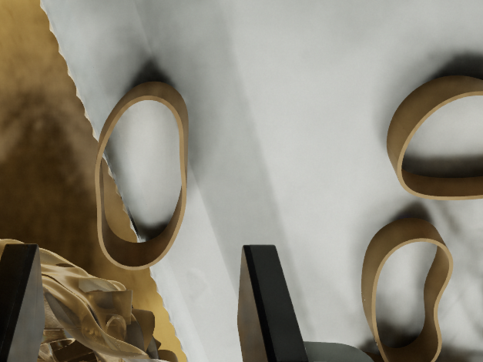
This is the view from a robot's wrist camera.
From the hand's current position, the surface at column 444, row 274 is to the right.
From the hand's current position, the surface at column 386, row 223 is to the right.
Projected onto the approach axis, the distance from the fingertips to the surface at column 386, row 223 comes to six centimetres.
